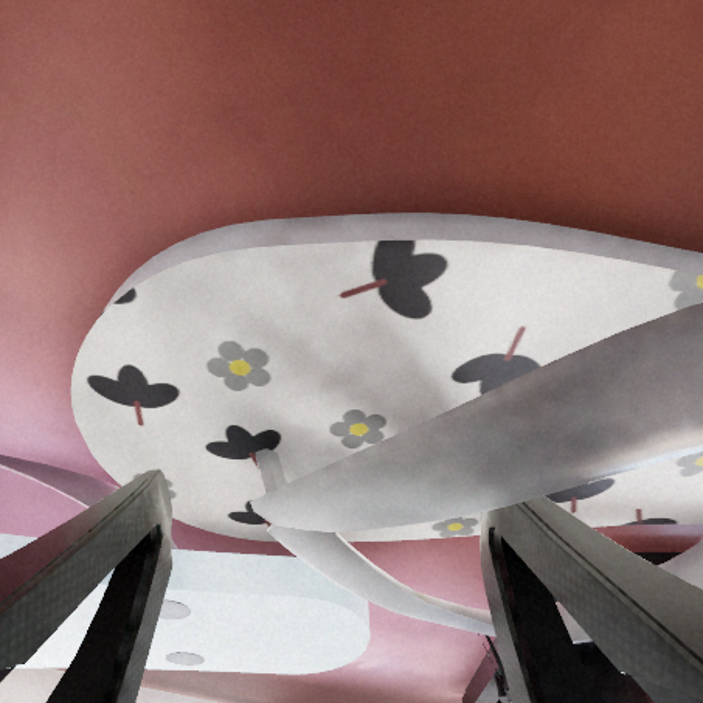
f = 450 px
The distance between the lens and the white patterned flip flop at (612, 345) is 0.06 m.
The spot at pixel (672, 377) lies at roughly 0.06 m from the camera.
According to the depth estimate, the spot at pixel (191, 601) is 0.12 m from the camera.
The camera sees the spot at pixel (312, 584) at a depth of 0.12 m.
